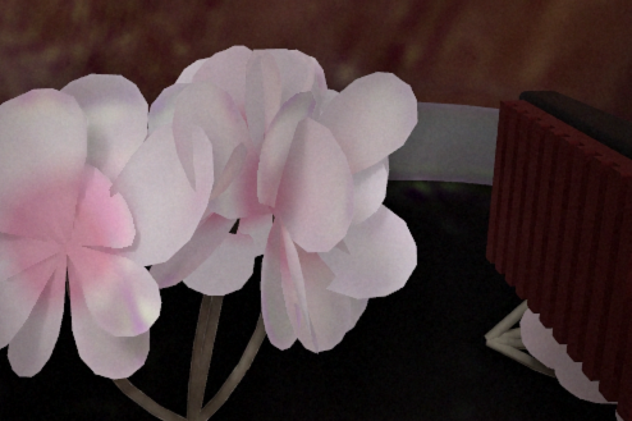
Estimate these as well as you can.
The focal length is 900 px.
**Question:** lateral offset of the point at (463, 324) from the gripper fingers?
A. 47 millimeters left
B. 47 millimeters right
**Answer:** B

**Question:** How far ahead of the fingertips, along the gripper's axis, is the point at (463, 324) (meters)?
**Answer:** 0.018 meters

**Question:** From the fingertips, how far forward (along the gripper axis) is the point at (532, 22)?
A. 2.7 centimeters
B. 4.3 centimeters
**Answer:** B

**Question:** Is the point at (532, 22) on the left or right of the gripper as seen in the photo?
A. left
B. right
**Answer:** B

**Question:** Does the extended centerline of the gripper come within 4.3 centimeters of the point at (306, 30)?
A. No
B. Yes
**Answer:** B

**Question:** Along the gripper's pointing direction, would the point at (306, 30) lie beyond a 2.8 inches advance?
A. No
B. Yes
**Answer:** A

